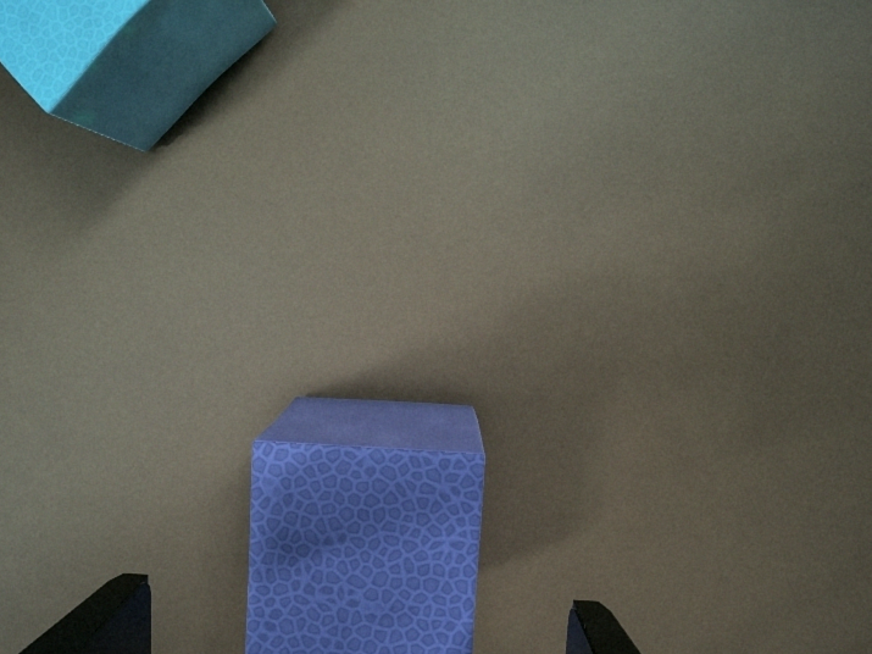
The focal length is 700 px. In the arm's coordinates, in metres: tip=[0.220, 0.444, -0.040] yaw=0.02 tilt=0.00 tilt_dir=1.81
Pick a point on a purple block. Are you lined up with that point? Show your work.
Purple block: at (381, 559)
Where the gripper would land: (370, 568)
Offset right in the image ≈ 0.002 m
Offset up in the image ≈ 0.003 m
Image right, in the arm's axes = (cos(yaw), sin(yaw)) = (cos(0.02), sin(0.02)) = (1.000, 0.020)
Image up, in the arm's axes = (-sin(yaw), cos(yaw)) = (-0.020, 1.000)
Move = offset right × image right + offset up × image up = 0.002 × (1.000, 0.020) + 0.003 × (-0.020, 1.000) = (0.002, 0.003) m
Target = tip + move = (0.220, 0.444) + (0.002, 0.003) = (0.222, 0.447) m
Distance to move = √(0.002² + 0.003²) = 0.004 m
Lined up (within 0.02 m)? 0.004 < 0.02, so yes
